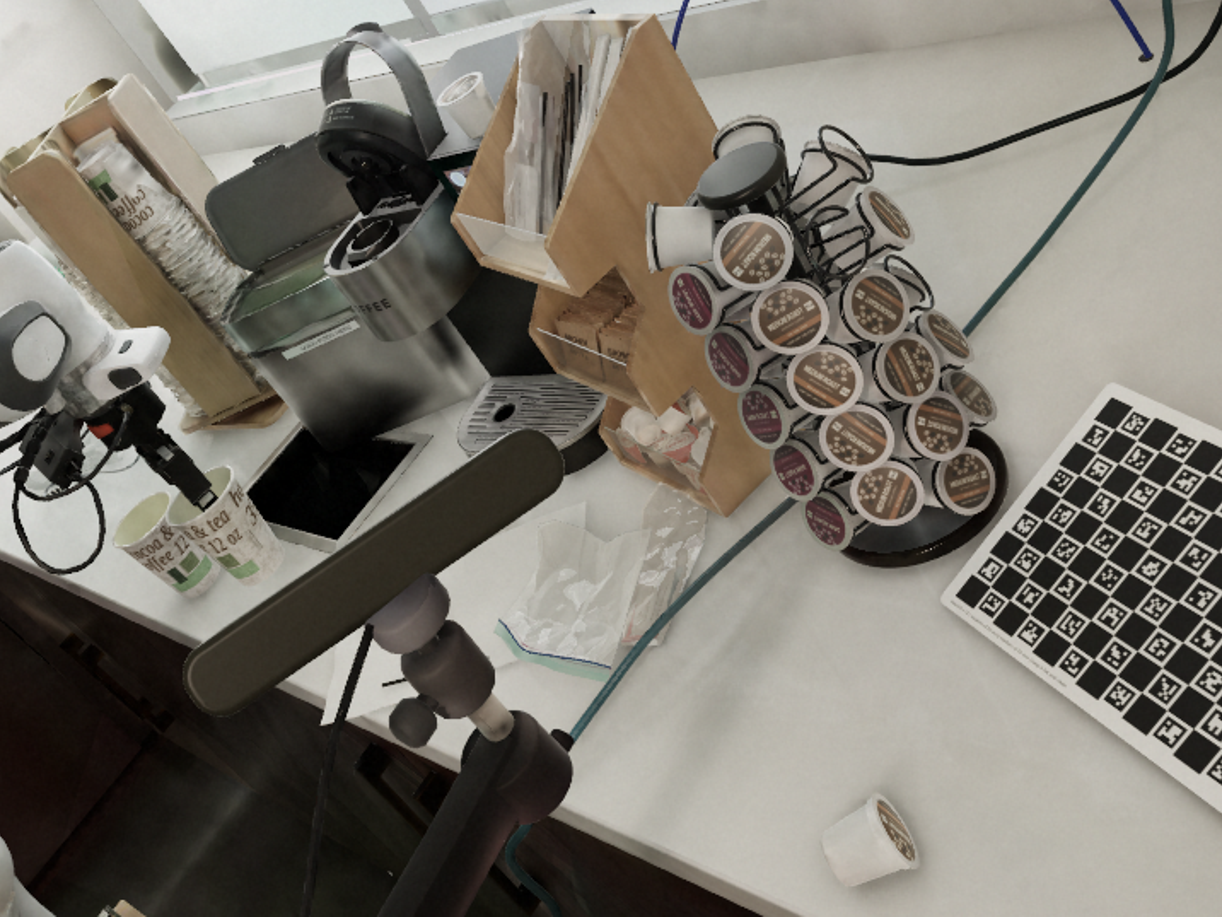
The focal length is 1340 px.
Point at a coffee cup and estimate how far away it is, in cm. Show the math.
Pixel: (241, 550)
Edges: (204, 551), (255, 508)
Size in pixels = √((255 − 204)² + (551 − 508)²) = 67 px
Physical size ≈ 7.0 cm
Depth = focal length × physical size ÷ size in pixels = 1340 × 7.0 ÷ 67 = 140.0 cm
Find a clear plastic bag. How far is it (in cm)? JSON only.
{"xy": [579, 613], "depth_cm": 116.5}
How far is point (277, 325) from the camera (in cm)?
155.7
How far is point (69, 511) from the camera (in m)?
2.020
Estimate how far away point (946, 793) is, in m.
0.874
